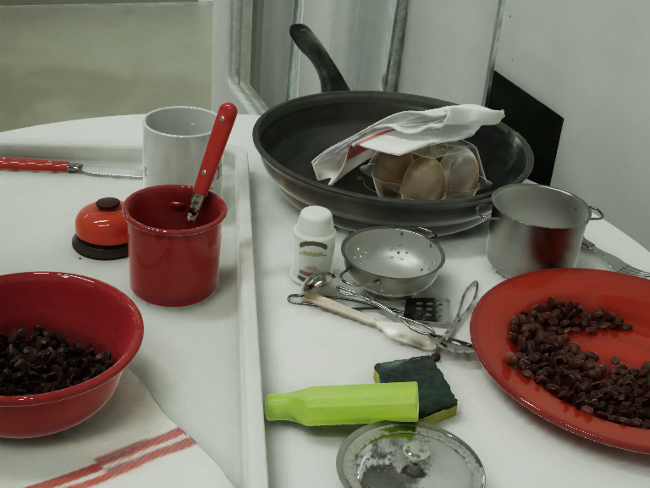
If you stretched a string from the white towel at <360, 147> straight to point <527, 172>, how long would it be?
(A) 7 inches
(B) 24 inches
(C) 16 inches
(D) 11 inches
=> A
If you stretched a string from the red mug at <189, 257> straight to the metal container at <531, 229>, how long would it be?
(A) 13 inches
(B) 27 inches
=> A
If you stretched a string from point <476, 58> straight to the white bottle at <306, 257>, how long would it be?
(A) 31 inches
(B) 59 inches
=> A
